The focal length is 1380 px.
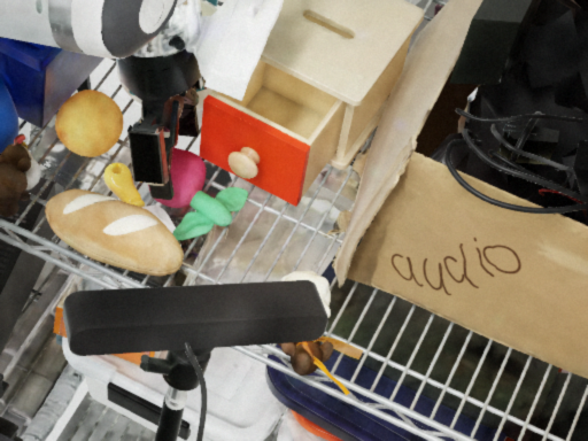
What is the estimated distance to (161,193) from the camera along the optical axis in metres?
1.33

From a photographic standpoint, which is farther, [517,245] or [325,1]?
[325,1]

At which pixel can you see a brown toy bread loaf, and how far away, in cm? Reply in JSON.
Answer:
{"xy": [148, 250], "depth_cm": 129.1}

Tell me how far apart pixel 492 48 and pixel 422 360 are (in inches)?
24.51

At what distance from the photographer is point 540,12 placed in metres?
1.35

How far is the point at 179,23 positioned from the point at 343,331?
0.64 metres

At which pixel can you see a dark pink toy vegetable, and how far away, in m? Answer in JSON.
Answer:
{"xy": [187, 169], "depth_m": 1.358}

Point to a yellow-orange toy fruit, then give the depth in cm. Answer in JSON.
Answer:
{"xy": [89, 130], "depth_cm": 135.7}

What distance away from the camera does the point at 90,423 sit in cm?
203.5

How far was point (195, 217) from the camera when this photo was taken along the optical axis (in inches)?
53.44

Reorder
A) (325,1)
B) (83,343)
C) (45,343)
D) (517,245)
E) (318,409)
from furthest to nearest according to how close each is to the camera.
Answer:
(45,343), (318,409), (325,1), (517,245), (83,343)

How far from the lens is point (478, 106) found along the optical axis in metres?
1.26

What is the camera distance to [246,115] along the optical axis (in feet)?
4.36

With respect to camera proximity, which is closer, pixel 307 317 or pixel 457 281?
pixel 307 317

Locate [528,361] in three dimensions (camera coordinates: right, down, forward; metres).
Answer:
(0.223, 0.134, 1.316)

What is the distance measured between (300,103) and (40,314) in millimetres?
642

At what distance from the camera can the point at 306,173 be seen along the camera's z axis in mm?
1355

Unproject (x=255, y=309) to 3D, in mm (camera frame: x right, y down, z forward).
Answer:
(-25, 58, 906)

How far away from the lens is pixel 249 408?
5.656 feet

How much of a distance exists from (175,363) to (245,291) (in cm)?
6.9
